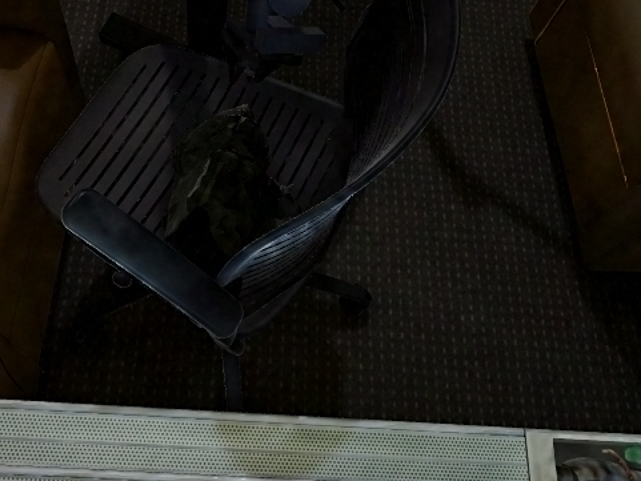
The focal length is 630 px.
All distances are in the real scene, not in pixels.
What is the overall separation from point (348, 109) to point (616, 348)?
3.080 feet

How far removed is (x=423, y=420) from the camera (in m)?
1.425

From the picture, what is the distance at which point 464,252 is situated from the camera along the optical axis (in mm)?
1612

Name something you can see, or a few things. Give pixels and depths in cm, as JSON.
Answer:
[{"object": "camouflage cloth", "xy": [259, 203], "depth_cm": 105.9}, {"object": "black office armchair", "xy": [384, 115], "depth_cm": 83.6}]

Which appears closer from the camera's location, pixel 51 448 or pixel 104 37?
pixel 51 448

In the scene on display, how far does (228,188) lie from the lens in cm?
96.1

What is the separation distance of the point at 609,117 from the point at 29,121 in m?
1.224

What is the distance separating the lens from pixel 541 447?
83.6 cm

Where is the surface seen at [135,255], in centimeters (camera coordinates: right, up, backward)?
(-20.1, -1.6, -67.6)

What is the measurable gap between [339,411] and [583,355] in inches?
24.00

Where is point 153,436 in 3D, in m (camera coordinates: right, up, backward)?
(-0.204, -0.240, -0.761)

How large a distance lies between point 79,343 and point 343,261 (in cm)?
64.0

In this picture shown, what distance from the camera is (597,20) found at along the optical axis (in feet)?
4.988

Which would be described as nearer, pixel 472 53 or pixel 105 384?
pixel 105 384

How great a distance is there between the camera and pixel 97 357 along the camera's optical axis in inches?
53.64

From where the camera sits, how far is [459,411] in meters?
1.447

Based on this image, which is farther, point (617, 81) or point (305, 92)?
point (617, 81)

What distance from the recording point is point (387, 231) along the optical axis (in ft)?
5.255
